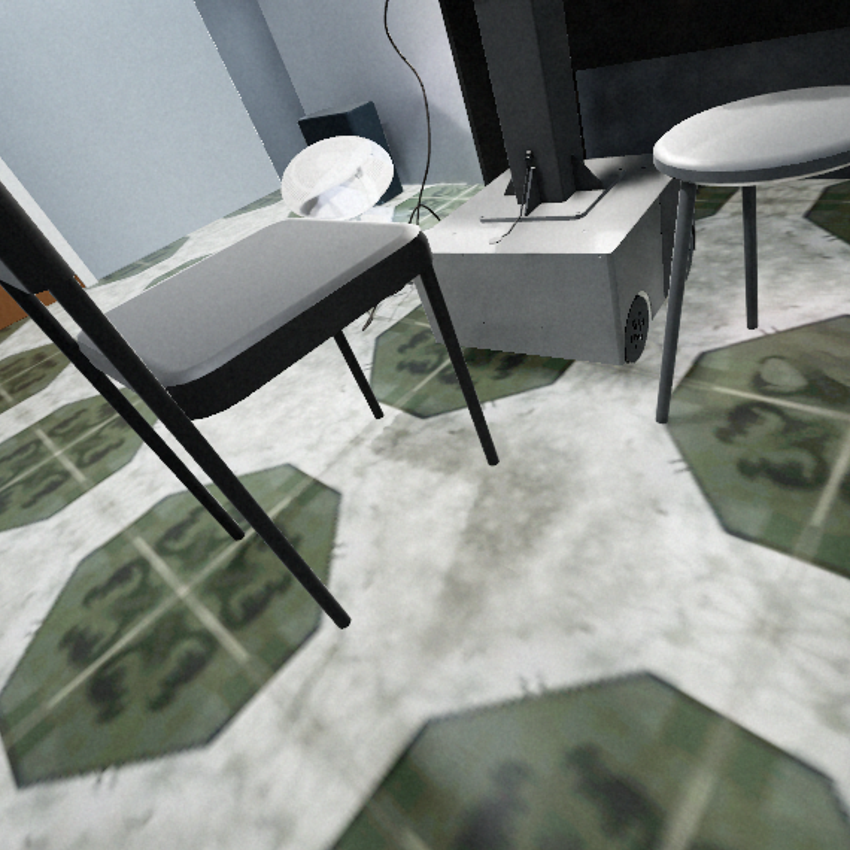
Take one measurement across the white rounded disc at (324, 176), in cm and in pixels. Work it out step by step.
Actual size ≈ 43.1 cm
Edges: (283, 174), (390, 180)
Size in the image = √((390 − 283)² + (180 − 174)²) = 107 px
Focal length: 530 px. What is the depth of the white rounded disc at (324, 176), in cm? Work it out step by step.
Depth = focal length × actual size ÷ size in the image = 530 × 43.1 ÷ 107 = 213.5 cm
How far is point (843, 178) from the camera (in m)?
1.591
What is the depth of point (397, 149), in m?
2.663
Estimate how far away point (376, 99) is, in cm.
253.5
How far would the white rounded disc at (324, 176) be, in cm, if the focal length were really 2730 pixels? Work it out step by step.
Depth = focal length × actual size ÷ size in the image = 2730 × 43.1 ÷ 107 = 1099.7 cm
